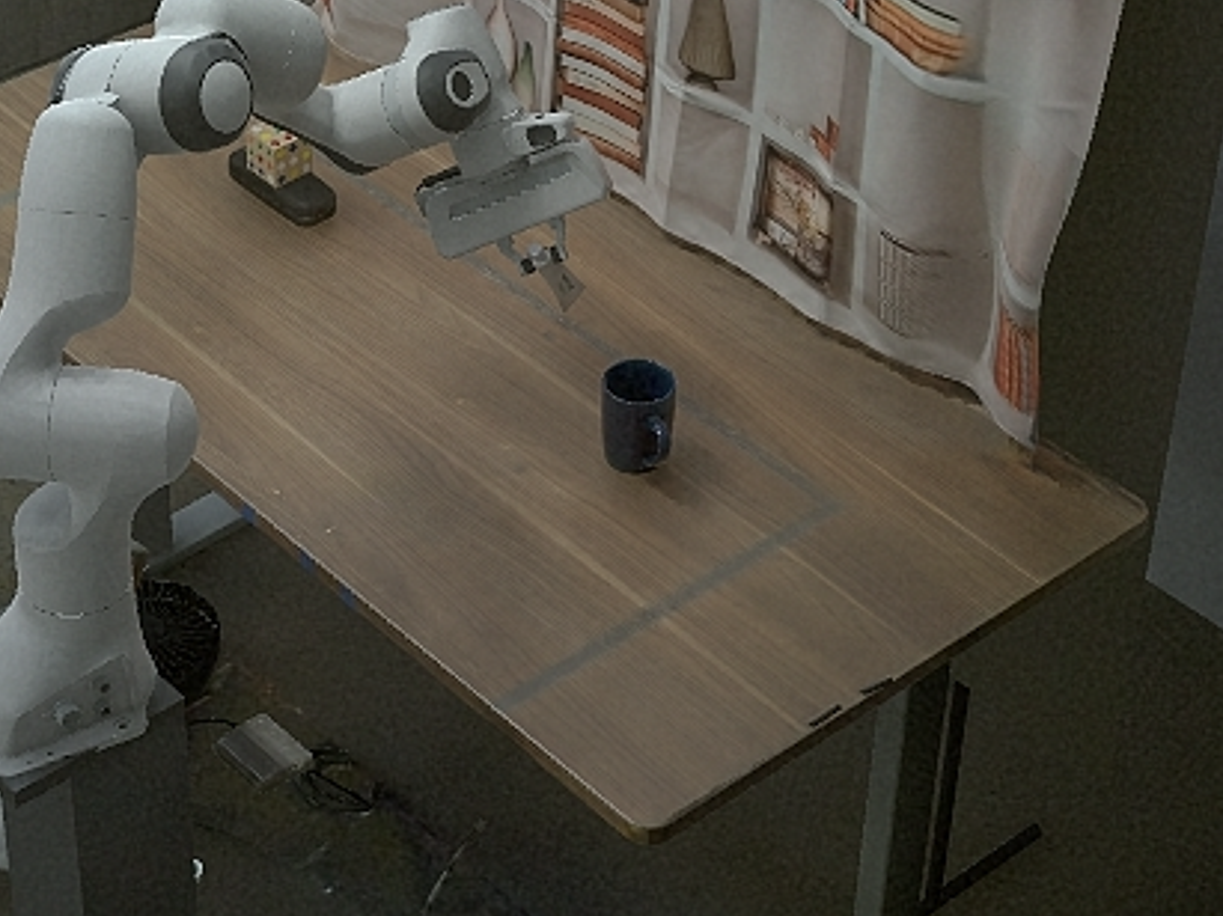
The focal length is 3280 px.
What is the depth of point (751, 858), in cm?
429.6
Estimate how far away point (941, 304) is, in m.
3.60
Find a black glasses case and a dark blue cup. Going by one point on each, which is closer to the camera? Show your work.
Black glasses case: pixel (313, 206), depth ~ 388.5 cm
Dark blue cup: pixel (647, 435), depth ~ 350.7 cm
Depths: 350.7 < 388.5
Answer: dark blue cup
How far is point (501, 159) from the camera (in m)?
3.47
